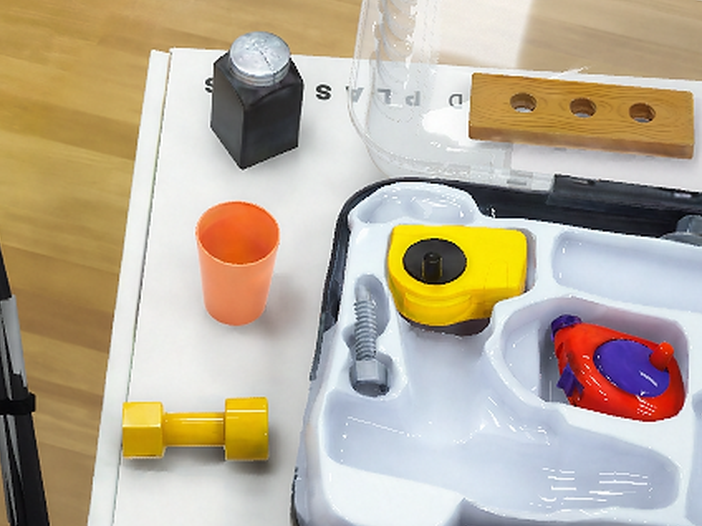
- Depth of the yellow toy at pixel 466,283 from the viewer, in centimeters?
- 114.9 centimetres
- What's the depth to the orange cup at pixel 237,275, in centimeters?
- 116.0 centimetres
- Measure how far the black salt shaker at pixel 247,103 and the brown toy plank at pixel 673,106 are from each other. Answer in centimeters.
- 22.6 centimetres
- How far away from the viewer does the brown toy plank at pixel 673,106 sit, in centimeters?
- 128.3 centimetres
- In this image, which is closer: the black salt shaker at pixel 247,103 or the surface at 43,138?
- the black salt shaker at pixel 247,103
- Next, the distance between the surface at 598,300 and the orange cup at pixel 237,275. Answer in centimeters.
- 16.8 centimetres
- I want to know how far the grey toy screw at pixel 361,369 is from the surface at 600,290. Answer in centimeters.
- 12.9 centimetres
